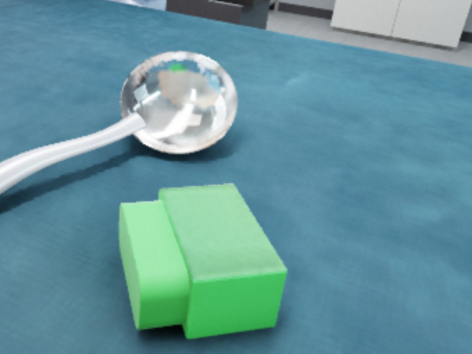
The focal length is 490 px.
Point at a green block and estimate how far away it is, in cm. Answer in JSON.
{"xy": [222, 253], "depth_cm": 18.9}
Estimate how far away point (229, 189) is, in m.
0.230
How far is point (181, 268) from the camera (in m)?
0.182
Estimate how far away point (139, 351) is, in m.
0.182
